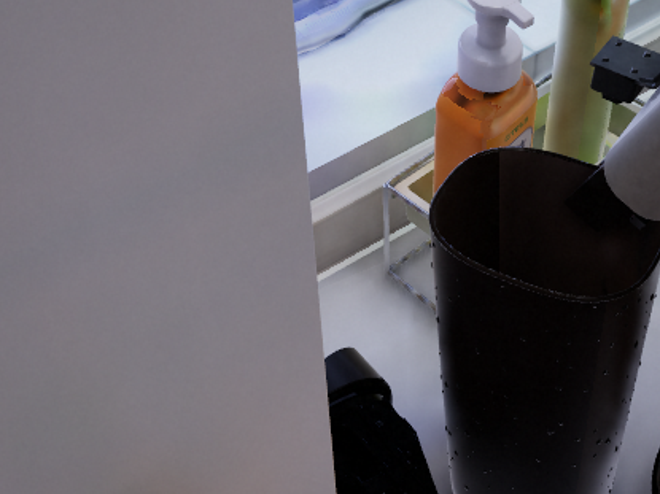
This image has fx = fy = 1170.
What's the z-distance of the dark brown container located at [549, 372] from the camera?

24.9 inches.

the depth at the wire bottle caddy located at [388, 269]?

Looks like 37.2 inches.

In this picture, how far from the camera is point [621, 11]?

The camera is 31.1 inches from point [621, 11].

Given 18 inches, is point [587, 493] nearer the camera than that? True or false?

false

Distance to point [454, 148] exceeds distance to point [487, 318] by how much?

Close to 7.4 inches.

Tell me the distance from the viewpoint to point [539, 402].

Maybe 25.7 inches.

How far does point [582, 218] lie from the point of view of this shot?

The camera is 26.7 inches from point [582, 218].

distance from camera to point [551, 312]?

Approximately 23.5 inches.

